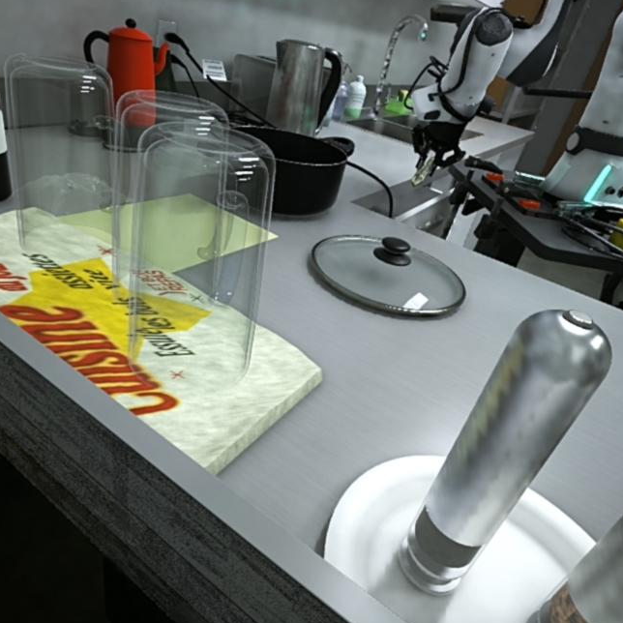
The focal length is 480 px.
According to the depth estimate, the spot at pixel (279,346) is 0.515 m from the camera.
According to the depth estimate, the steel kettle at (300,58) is 1.190 m from the camera.
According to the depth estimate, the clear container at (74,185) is 0.528 m from the camera.
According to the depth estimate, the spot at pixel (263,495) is 0.361 m from the camera.
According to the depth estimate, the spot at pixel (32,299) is 0.493 m from the camera.
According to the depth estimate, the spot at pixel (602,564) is 0.262 m from the camera.
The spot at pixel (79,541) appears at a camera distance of 1.087 m.
